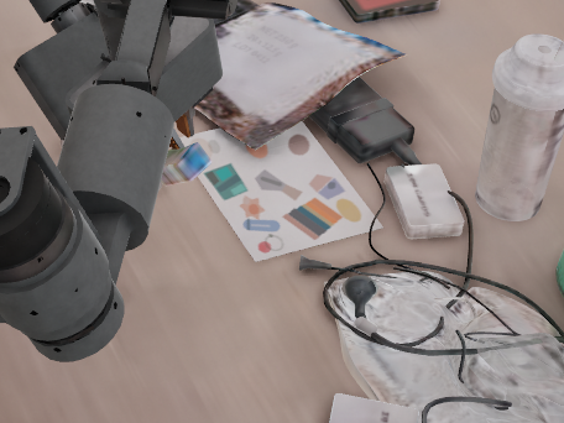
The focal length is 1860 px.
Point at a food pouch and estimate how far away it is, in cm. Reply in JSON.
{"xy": [286, 41], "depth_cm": 219.7}
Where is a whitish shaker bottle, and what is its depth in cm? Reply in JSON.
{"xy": [520, 170], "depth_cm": 197.2}
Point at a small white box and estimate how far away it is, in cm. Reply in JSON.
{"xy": [408, 184], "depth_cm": 202.7}
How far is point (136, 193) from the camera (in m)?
1.235
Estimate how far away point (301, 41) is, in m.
2.196
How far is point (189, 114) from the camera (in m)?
1.622
